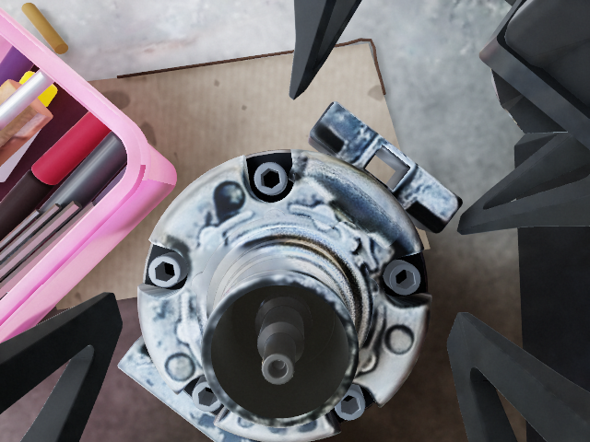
The segment joining the grey metal compressor located at (x=242, y=262) and pixel (x=370, y=112) has a length of 9.2 inches.
The estimated depth of the grey metal compressor located at (x=242, y=262) from the camera is 4.8 inches.
Of the two, pixel (x=519, y=190) and pixel (x=320, y=367), the one nearest the camera is pixel (x=320, y=367).
Ranking pixel (x=305, y=312) and pixel (x=370, y=112) by depth, the farther comes out as pixel (x=370, y=112).
Between pixel (x=124, y=80) and pixel (x=327, y=163), the object deeper in the scene is pixel (x=124, y=80).
